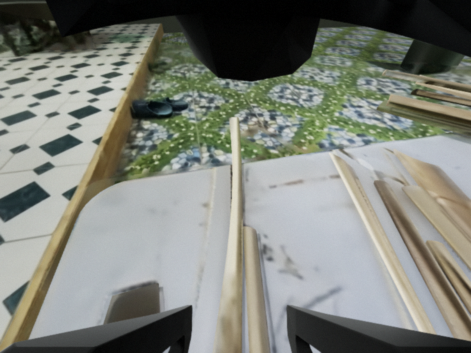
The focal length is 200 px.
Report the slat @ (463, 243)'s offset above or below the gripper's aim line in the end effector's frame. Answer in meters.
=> 0.028 m up
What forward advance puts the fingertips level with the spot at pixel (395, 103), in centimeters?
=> 17.7 cm
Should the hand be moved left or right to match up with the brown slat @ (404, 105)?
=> right
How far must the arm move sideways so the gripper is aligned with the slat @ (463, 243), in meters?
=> 0.167 m to the right
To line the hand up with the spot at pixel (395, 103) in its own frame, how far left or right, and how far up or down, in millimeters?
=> 238 mm to the right, 204 mm up
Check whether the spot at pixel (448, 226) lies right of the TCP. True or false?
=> true
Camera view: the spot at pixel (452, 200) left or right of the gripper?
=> right
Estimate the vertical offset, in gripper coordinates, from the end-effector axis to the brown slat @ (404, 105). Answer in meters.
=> 0.198 m up
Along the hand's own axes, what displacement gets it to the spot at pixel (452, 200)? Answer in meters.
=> 0.201 m to the right, 0.060 m up, 0.079 m forward
